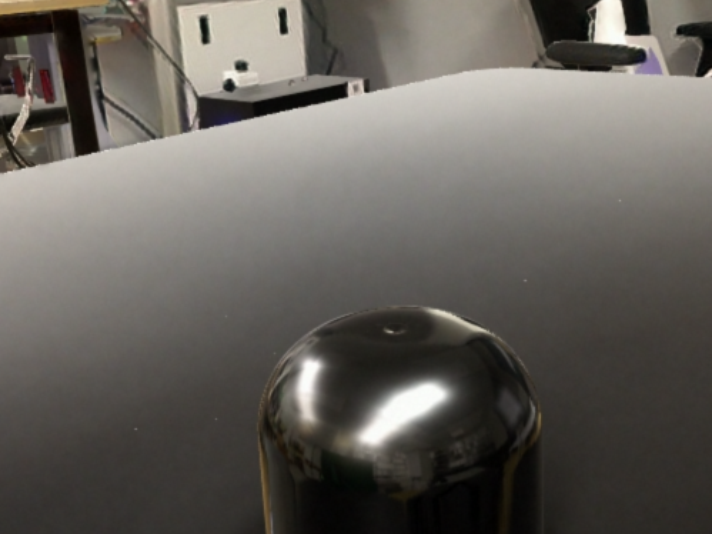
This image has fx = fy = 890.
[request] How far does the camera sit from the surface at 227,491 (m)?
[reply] Approximately 0.206 meters.
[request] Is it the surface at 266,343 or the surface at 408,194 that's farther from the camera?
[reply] The surface at 408,194.
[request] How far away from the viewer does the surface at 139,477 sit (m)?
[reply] Approximately 0.214 meters.
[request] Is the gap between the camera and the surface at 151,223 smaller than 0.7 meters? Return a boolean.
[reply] True
